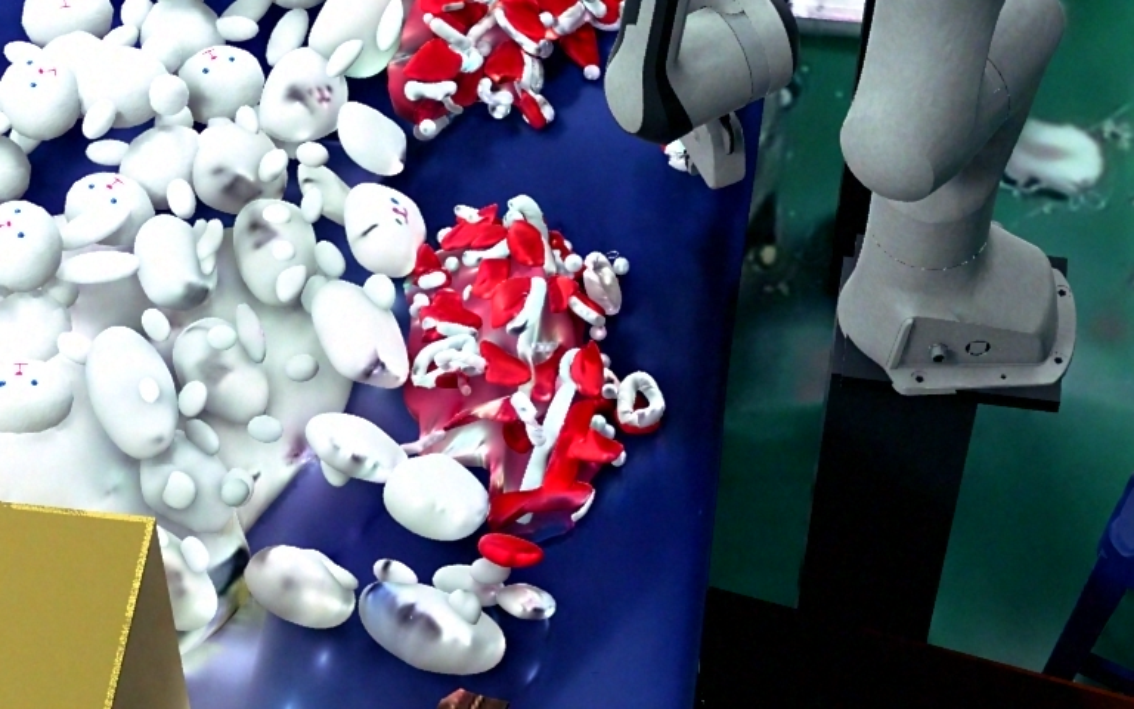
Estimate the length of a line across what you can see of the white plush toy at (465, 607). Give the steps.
True span ~ 15.7 cm
Endpoints: (367, 631), (541, 589)
Apparent span = sqrt((541 - 367)**2 + (631 - 589)**2) = 179 px
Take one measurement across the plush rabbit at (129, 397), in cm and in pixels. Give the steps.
True span ~ 8.8 cm
Endpoints: (104, 430), (161, 357)
Apparent span = sqrt((161 - 104)**2 + (430 - 357)**2) = 93 px
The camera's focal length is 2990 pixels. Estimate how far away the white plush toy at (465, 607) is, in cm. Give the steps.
Distance = focal length * true span / apparent span = 2990 * 15.7 / 179 = 262.3 cm
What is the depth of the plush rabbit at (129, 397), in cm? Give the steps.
Distance = focal length * true span / apparent span = 2990 * 8.8 / 93 = 282.9 cm
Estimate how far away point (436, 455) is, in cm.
268.5
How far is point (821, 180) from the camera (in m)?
3.836
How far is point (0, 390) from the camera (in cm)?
269.3
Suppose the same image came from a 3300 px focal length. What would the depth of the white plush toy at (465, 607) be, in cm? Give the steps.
Distance = focal length * true span / apparent span = 3300 * 15.7 / 179 = 289.4 cm
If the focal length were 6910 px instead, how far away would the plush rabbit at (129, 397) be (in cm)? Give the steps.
Distance = focal length * true span / apparent span = 6910 * 8.8 / 93 = 653.8 cm
